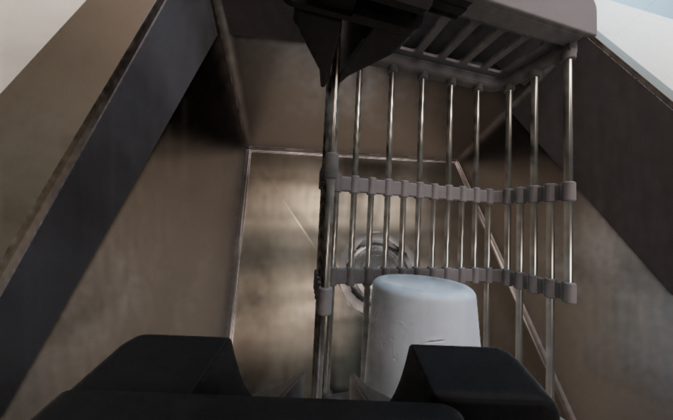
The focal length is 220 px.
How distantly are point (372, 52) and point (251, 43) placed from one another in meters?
0.16

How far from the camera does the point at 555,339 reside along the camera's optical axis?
25.6 cm

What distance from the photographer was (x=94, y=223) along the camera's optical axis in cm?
7.1

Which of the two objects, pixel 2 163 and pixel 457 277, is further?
pixel 457 277

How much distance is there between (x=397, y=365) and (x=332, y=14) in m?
0.19

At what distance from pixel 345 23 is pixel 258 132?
20.1 cm

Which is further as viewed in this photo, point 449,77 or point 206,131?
point 449,77

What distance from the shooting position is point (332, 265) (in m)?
0.20

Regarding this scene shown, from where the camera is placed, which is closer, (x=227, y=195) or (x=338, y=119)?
(x=227, y=195)

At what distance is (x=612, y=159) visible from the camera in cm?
21.3

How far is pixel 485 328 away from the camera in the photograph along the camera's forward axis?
0.24 meters

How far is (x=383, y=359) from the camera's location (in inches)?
5.89

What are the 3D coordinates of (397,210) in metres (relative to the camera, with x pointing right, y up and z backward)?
(0.088, -0.001, -0.325)

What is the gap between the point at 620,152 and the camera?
0.21m

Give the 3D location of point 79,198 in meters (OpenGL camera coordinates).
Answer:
(-0.076, 0.003, -0.066)

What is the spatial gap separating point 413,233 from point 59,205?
0.31 meters

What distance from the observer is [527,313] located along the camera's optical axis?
0.933 ft
